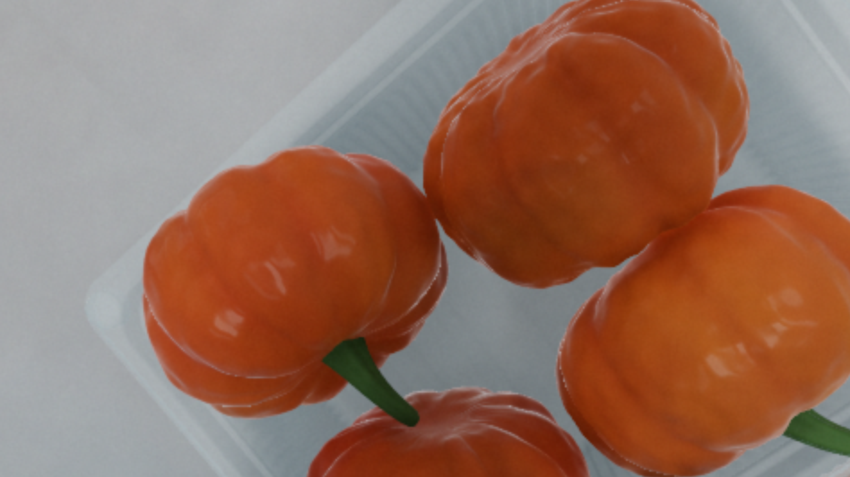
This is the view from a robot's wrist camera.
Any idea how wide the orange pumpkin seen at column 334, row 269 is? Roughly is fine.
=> approx. 8 centimeters
